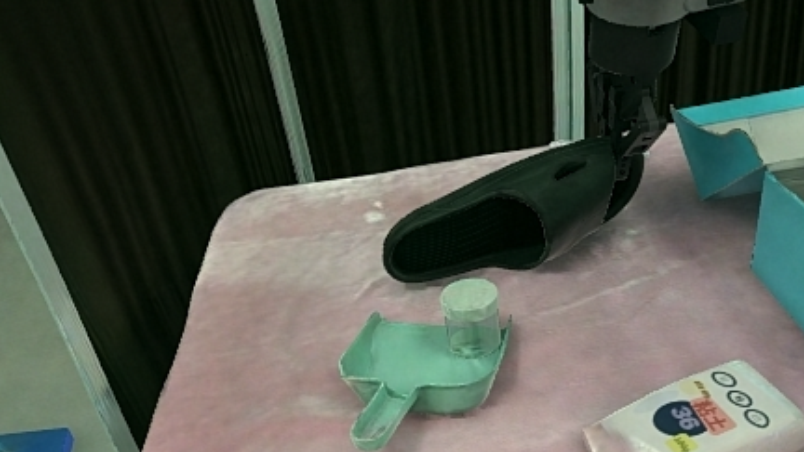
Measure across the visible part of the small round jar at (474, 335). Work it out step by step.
Actual size ≈ 4.4 cm
Opposite edges: (448, 339), (500, 332)
Apparent size = √((500 - 448)² + (339 - 332)²) = 52 px
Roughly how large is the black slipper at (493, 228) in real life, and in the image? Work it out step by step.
Actual size ≈ 27.7 cm
Opposite edges: (391, 276), (643, 159)
Apparent size = √((643 - 391)² + (276 - 159)²) = 278 px
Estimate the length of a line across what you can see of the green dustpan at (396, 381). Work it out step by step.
Actual size ≈ 11.7 cm
Opposite edges: (344, 380), (491, 384)
Apparent size = √((491 - 344)² + (384 - 380)²) = 147 px
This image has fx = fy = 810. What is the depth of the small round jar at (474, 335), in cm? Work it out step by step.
Depth = focal length · actual size / apparent size = 810 · 4.4 / 52 = 68.5 cm
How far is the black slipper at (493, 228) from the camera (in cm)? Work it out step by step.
Depth = focal length · actual size / apparent size = 810 · 27.7 / 278 = 80.7 cm
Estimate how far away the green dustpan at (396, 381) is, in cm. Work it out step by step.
Depth = focal length · actual size / apparent size = 810 · 11.7 / 147 = 64.5 cm
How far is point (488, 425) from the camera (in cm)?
62.3
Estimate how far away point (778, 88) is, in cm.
130.6
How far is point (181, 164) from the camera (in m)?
1.225
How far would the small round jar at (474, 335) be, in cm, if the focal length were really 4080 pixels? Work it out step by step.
Depth = focal length · actual size / apparent size = 4080 · 4.4 / 52 = 345.2 cm
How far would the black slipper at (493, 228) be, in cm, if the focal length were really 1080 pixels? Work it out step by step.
Depth = focal length · actual size / apparent size = 1080 · 27.7 / 278 = 107.6 cm
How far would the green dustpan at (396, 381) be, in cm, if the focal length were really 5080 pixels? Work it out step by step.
Depth = focal length · actual size / apparent size = 5080 · 11.7 / 147 = 404.3 cm
